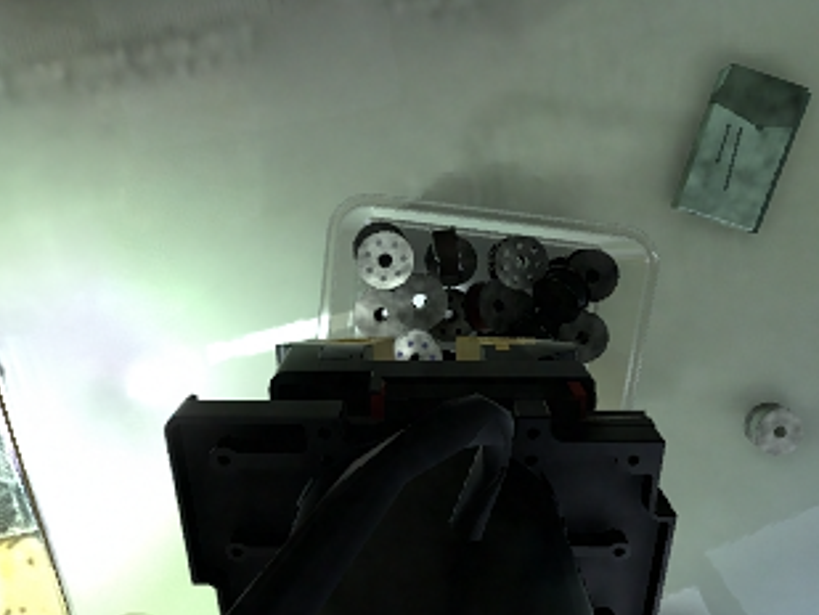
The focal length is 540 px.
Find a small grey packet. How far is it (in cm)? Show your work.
Position in the image: (756, 157)
Edge pixels: (714, 222), (768, 74)
Span in the image = sqrt((768 - 714)^2 + (222 - 74)^2) = 158 px
Actual span: about 6.0 cm
Distance = focal length * actual span / span in the image = 540 * 6.0 / 158 = 20.5 cm
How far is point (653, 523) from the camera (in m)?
0.12
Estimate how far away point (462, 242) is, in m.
0.22
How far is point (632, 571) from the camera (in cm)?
12.0
